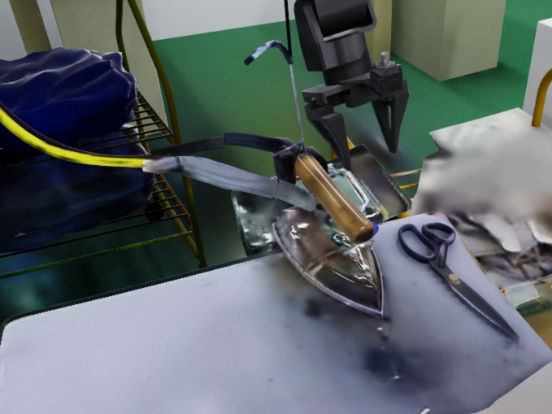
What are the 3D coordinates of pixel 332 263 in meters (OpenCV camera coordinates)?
(0.070, 0.070, 0.736)

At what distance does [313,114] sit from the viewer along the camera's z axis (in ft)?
2.229

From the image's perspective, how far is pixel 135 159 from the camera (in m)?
0.718

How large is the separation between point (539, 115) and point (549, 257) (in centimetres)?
48.7

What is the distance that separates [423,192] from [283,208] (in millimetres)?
489

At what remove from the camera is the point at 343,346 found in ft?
2.228

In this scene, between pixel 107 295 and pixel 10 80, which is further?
pixel 10 80

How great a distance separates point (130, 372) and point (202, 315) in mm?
111

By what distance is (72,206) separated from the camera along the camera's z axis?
1670mm

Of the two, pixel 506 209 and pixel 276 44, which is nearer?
pixel 276 44

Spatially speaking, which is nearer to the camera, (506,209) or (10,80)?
(506,209)

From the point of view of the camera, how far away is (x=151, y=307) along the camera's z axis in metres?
0.757

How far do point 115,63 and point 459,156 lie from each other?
1.026 meters

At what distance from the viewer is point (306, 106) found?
2.291ft

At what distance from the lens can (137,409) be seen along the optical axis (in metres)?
0.632

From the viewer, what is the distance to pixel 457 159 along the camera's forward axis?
4.403 ft

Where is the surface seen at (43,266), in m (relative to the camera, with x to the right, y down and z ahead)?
(-0.677, 0.173, 1.740)
